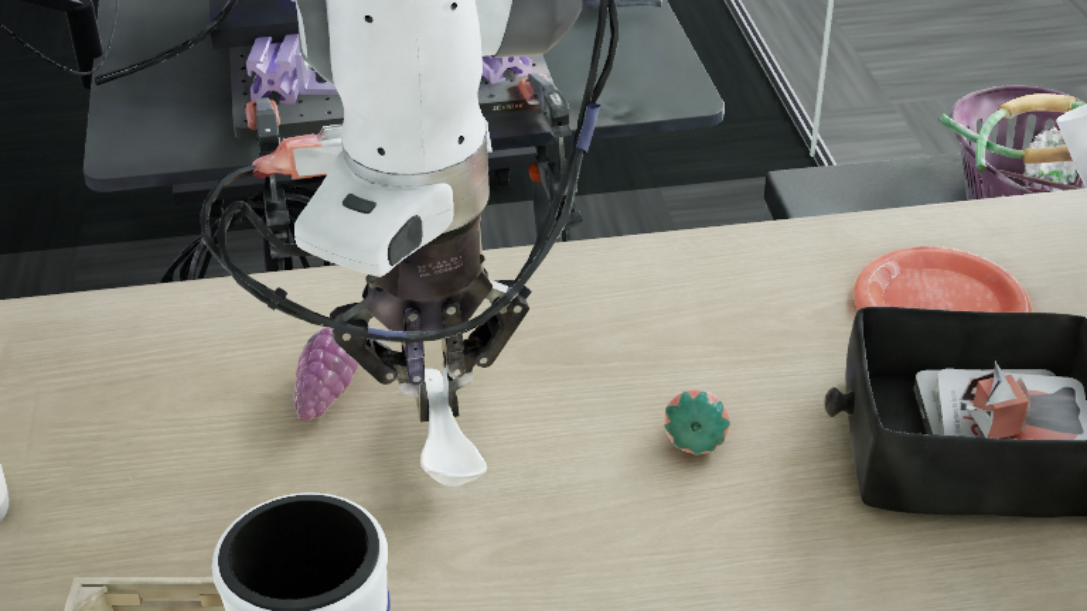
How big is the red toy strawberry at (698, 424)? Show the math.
Actual size ≈ 4.5 cm
Edges: (673, 398), (719, 445)
Apparent size = √((719 - 673)² + (445 - 398)²) = 66 px
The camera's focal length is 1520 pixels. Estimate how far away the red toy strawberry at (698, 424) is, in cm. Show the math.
Distance from the camera = focal length · actual size / apparent size = 1520 · 4.5 / 66 = 103.6 cm
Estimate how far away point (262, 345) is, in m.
1.159
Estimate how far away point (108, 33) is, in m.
1.570
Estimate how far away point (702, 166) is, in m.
2.728
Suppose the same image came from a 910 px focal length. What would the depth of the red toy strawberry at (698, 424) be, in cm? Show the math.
Distance from the camera = focal length · actual size / apparent size = 910 · 4.5 / 66 = 62.0 cm
